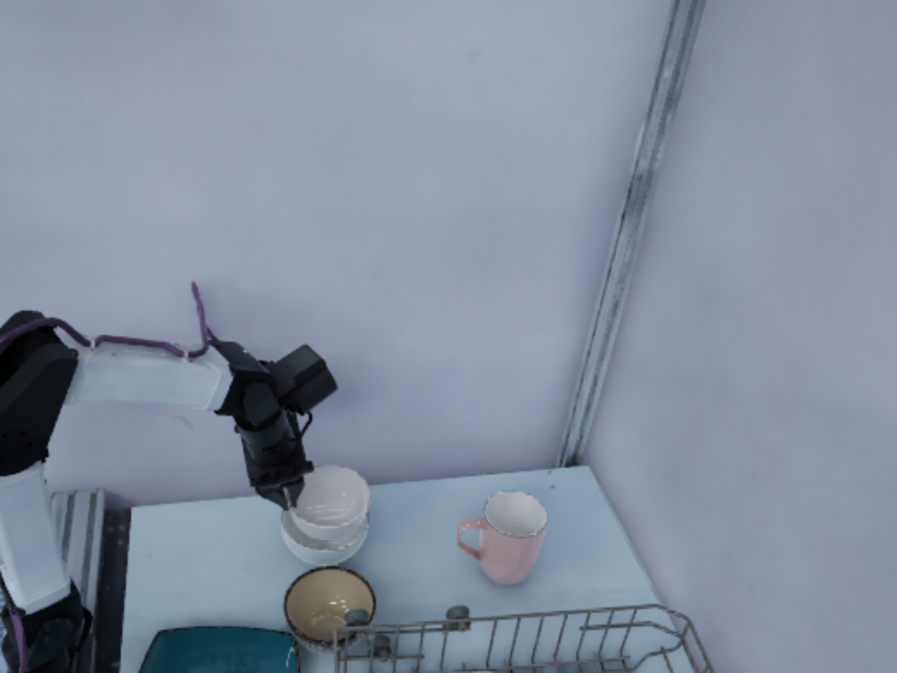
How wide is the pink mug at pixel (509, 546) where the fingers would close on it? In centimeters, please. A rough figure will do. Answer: 12 centimetres
